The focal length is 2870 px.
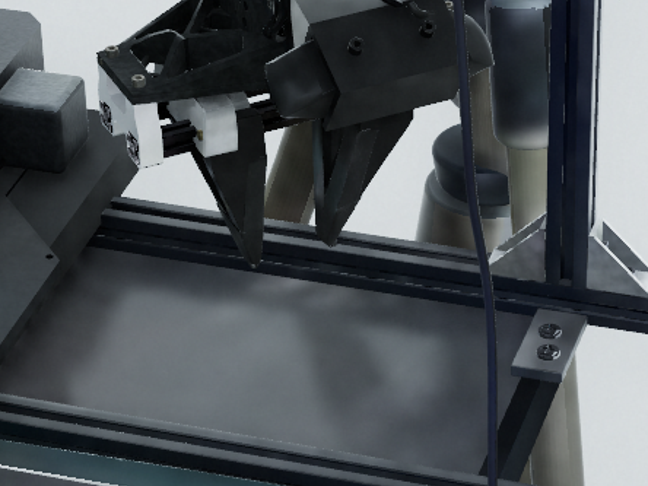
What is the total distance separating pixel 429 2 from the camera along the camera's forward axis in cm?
110.0

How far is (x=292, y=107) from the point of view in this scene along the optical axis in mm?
1077

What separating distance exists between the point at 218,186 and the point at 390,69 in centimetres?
13.2

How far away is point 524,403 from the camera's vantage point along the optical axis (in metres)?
1.29

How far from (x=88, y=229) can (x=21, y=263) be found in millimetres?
68

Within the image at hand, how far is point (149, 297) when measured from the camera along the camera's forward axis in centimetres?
137.4

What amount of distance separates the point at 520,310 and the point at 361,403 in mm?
102

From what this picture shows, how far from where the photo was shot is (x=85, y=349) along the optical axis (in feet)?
4.39

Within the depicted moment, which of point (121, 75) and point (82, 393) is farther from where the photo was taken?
point (82, 393)

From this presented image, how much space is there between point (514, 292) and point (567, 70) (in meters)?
0.12

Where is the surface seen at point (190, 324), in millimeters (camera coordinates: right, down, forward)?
(-63, 39, 1353)

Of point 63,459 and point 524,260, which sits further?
point 524,260

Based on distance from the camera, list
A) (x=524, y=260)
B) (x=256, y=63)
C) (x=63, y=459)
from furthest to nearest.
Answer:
(x=524, y=260), (x=63, y=459), (x=256, y=63)

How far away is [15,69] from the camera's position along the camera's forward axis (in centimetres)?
140.3

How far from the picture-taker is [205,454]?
1.23 metres

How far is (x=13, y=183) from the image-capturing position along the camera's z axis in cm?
138.6

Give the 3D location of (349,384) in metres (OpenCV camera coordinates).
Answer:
(0.012, 0.065, 1.308)

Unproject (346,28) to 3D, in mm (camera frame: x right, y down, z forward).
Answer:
(9, -81, 1087)

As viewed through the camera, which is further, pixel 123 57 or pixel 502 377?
pixel 502 377

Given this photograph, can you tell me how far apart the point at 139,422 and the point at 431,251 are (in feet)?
0.62

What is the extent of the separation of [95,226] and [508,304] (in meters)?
0.21

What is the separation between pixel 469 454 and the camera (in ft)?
4.14

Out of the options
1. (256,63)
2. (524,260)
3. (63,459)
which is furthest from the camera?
(524,260)
